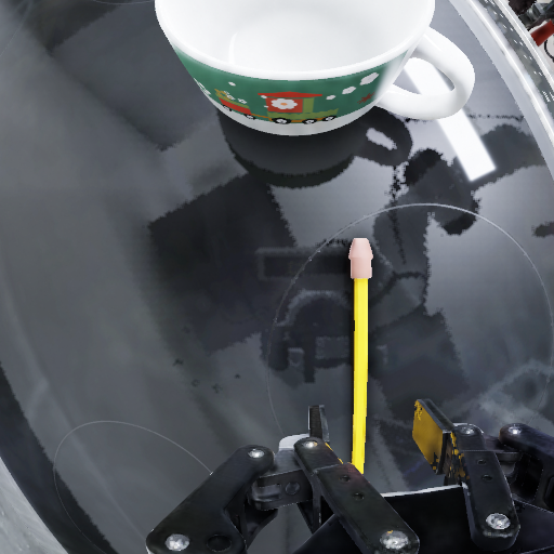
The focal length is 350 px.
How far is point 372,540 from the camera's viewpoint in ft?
0.187

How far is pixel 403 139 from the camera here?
0.196 meters

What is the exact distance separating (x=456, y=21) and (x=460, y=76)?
0.446 ft

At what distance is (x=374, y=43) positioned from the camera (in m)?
0.176

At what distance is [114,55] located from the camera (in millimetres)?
205

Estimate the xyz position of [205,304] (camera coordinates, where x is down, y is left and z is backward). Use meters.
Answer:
(0.016, 0.043, -0.205)

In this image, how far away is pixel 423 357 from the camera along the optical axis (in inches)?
7.82

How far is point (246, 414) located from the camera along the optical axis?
0.675 ft

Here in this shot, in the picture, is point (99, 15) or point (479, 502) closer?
point (479, 502)

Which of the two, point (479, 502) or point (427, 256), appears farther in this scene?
point (427, 256)

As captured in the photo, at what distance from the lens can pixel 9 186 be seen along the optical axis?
21.2 cm

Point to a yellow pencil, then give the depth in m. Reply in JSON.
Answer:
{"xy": [360, 255], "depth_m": 0.187}

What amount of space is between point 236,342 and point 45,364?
5.82 inches

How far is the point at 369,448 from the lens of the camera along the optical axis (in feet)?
0.662

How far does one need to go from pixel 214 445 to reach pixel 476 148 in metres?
0.259

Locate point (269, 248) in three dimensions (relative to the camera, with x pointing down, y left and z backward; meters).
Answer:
(-0.017, 0.004, -0.202)

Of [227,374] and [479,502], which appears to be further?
[227,374]

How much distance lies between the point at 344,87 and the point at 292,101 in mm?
21
